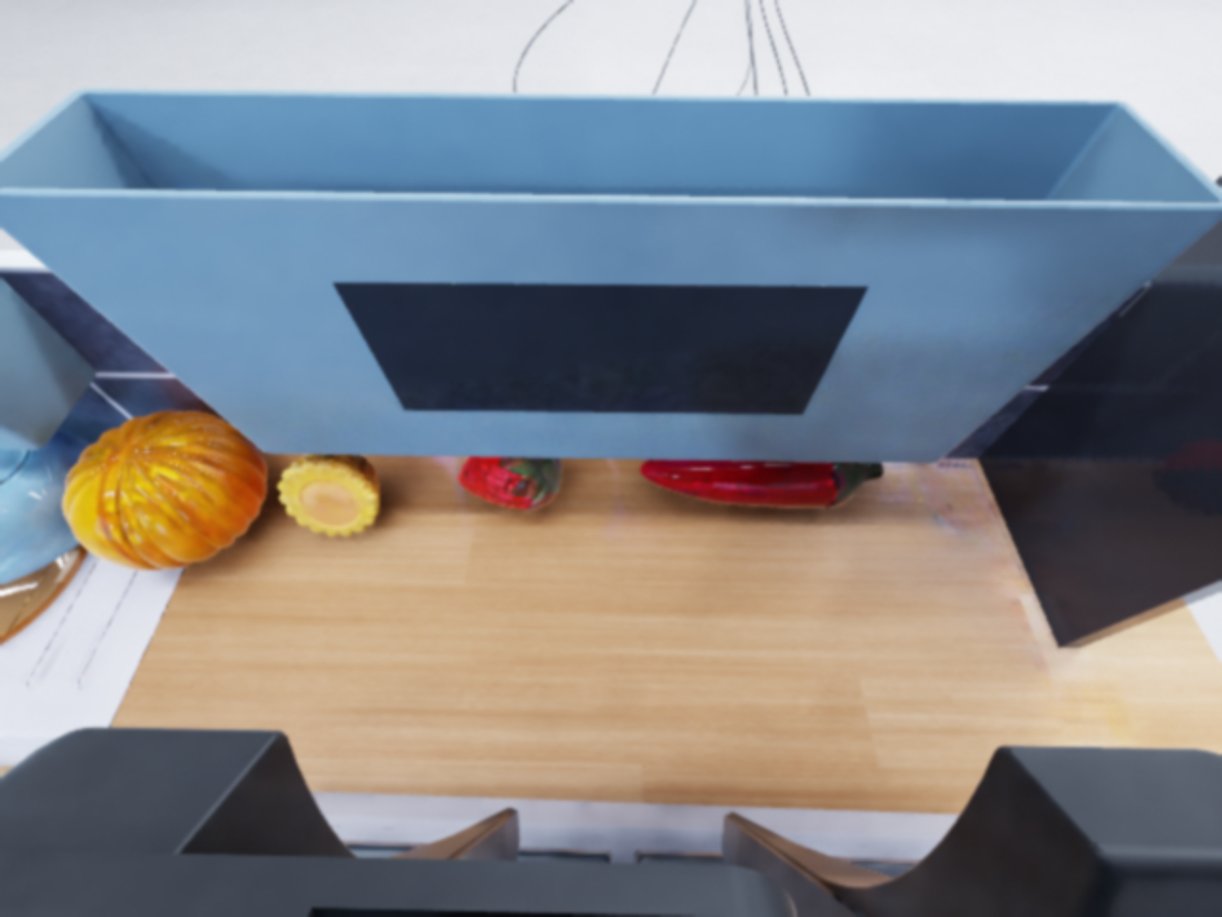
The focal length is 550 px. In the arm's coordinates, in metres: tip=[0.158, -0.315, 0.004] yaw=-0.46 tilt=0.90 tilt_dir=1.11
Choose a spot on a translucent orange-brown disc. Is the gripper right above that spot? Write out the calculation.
Translucent orange-brown disc: at (35, 595)
Going straight down, the gripper lands at: (618, 827)
Error right in the image ≈ -0.224 m
Error up in the image ≈ 0.070 m
Image right, in the arm's axes = (cos(yaw), sin(yaw)) = (cos(-0.46), sin(-0.46)) = (0.896, -0.444)
Image up, in the arm's axes = (-sin(yaw), cos(yaw)) = (0.444, 0.896)
Move = error right · image right + error up · image up = -0.224 · (0.896, -0.444) + 0.070 · (0.444, 0.896) = (-0.170, 0.162) m
Target = tip + move = (0.158, -0.315) + (-0.170, 0.162) = (-0.012, -0.153) m
Distance to move = √((-0.170)² + 0.162²) = 0.235 m
Lined up (within 0.02 m)? 0.235 ≥ 0.02, so no
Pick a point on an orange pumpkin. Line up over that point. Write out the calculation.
Orange pumpkin: at (209, 484)
Going straight down, the gripper lands at: (618, 827)
Error right in the image ≈ -0.153 m
Error up in the image ≈ 0.103 m
Image right, in the arm's axes = (cos(yaw), sin(yaw)) = (cos(-0.46), sin(-0.46)) = (0.896, -0.444)
Image up, in the arm's axes = (-sin(yaw), cos(yaw)) = (0.444, 0.896)
Move = error right · image right + error up · image up = -0.153 · (0.896, -0.444) + 0.103 · (0.444, 0.896) = (-0.091, 0.160) m
Target = tip + move = (0.158, -0.315) + (-0.091, 0.160) = (0.067, -0.155) m
Distance to move = √((-0.091)² + 0.160²) = 0.184 m
Lined up already (within 0.02 m)? 0.184 ≥ 0.02, so no
